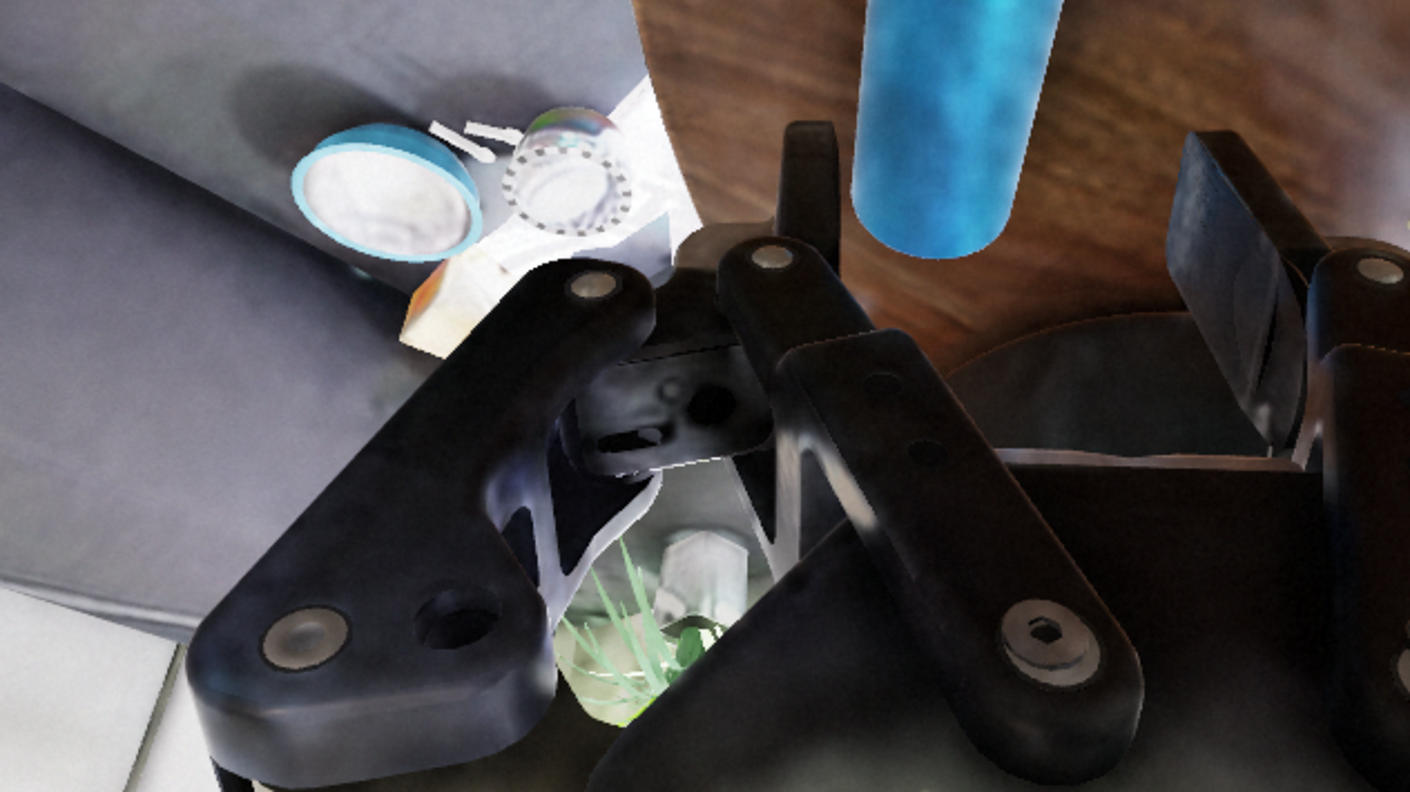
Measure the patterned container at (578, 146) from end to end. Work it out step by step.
True size ≈ 12.4 cm
Opposite edges: (506, 171), (631, 171)
Size in the image = 631 - 506 = 125 px
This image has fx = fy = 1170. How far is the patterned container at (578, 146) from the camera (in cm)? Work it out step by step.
Distance = focal length * true size / size in the image = 1170 * 12.4 / 125 = 116.1 cm
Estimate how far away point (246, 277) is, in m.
1.315
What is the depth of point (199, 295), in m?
1.265
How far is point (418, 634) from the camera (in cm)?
8.1
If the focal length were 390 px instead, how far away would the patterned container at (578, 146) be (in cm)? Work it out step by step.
Distance = focal length * true size / size in the image = 390 * 12.4 / 125 = 38.7 cm
